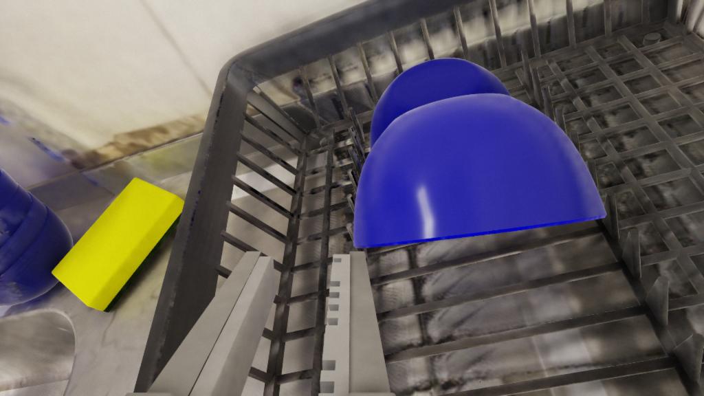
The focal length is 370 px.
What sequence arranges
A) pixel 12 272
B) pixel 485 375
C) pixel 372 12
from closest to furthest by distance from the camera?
pixel 485 375
pixel 372 12
pixel 12 272

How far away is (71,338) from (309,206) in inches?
12.02

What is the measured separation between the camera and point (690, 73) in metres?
0.265

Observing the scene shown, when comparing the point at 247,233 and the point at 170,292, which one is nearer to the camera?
the point at 170,292

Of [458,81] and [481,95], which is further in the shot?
[458,81]

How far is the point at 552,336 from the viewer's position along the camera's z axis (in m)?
0.197

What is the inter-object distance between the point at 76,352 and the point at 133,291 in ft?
0.196

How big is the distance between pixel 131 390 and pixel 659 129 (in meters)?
0.392

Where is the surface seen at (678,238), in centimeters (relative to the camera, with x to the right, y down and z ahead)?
(17.7, 2.2, 20.1)

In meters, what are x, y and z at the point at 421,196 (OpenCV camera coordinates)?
(0.024, -0.001, 0.128)

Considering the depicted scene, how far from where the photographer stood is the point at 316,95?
33.3cm

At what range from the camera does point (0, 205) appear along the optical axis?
0.309m

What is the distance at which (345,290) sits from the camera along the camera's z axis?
72 mm

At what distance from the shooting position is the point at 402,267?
256 millimetres

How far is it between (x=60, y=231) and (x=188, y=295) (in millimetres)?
273

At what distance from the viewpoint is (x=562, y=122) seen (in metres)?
0.222

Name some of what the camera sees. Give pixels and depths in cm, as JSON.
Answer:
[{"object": "black dish rack", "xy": [192, 293], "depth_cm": 17.9}]

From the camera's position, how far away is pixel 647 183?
0.205m
